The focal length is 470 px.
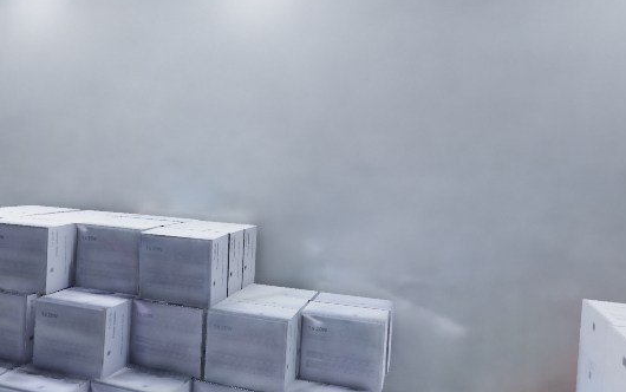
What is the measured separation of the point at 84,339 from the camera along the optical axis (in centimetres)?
52.7

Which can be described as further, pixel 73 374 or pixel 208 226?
pixel 208 226

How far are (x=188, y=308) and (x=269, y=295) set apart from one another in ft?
0.357

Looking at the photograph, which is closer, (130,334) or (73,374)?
(73,374)

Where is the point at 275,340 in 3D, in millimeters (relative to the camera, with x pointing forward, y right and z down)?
(516, -41, 159)

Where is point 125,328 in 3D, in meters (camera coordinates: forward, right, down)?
(0.554, -0.223, 0.158)

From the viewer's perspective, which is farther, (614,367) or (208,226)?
(208,226)

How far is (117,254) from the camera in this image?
584 millimetres

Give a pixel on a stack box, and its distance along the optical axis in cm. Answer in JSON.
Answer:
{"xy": [11, 265], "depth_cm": 57.1}

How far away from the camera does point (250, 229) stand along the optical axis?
25.48 inches

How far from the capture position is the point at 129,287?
58.0 centimetres

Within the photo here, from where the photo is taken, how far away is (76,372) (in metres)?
0.530

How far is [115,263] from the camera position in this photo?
1.919 ft

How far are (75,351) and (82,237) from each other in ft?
0.468

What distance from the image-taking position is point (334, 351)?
54.4 centimetres

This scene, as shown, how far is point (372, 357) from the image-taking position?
534mm

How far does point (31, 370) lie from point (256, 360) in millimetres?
263

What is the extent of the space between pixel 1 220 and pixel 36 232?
7.1cm
